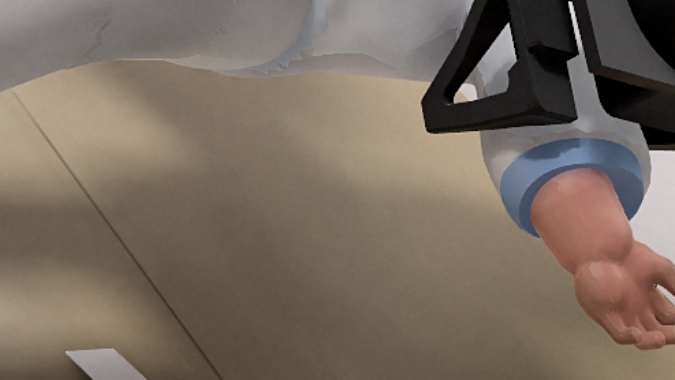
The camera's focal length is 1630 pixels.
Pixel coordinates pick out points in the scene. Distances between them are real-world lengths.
A straight line from point (601, 233) to point (88, 67) would be 14 inches long.
Checking point (182, 371) against point (88, 67), the one with less depth is point (182, 371).
The distance from the camera to point (506, 302) is 34 inches.
